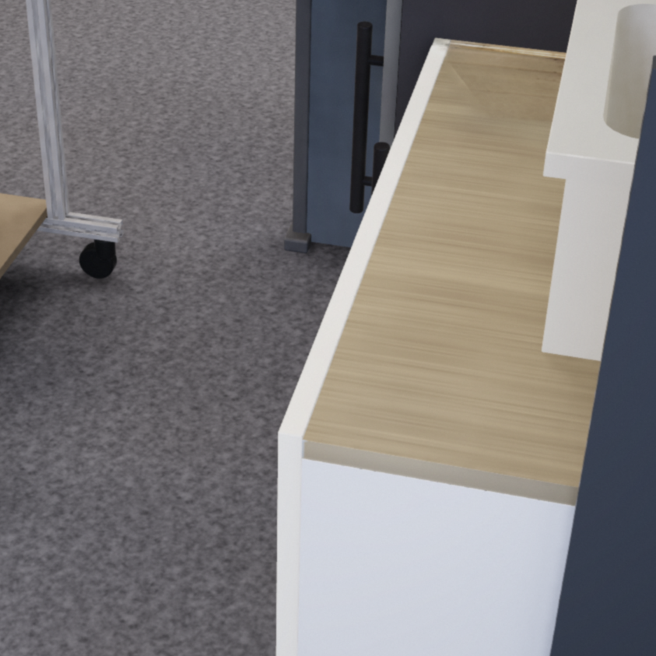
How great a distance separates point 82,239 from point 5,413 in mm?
336

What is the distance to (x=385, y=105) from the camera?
43.26 inches

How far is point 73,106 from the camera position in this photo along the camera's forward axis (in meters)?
1.99

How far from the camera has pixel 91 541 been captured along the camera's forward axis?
128.8 centimetres

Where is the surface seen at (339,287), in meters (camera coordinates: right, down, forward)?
(0.006, -0.022, 0.778)

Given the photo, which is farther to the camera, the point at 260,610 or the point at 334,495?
the point at 260,610

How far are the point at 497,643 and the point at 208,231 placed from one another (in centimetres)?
106.6

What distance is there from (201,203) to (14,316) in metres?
0.32

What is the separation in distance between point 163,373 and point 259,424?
134 mm

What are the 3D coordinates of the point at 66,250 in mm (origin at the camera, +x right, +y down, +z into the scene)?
(-315, -93, 1681)

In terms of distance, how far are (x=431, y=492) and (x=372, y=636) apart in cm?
11.1

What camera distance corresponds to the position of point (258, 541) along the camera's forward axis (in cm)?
129.5

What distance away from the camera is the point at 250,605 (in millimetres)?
1231

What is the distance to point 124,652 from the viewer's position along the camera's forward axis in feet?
3.89

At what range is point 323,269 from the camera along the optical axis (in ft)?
5.46

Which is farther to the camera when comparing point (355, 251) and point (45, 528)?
point (45, 528)

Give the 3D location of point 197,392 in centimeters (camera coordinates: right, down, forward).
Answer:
(-13.7, 6.8, 146.9)

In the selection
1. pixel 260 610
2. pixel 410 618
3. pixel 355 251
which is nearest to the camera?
pixel 410 618

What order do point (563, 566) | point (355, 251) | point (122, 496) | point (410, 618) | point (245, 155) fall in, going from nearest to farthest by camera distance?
1. point (563, 566)
2. point (410, 618)
3. point (355, 251)
4. point (122, 496)
5. point (245, 155)

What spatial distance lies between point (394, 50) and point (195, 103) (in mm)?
967

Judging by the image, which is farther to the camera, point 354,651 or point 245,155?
point 245,155

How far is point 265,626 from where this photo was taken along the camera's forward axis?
1213 mm

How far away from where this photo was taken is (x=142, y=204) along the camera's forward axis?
69.79 inches
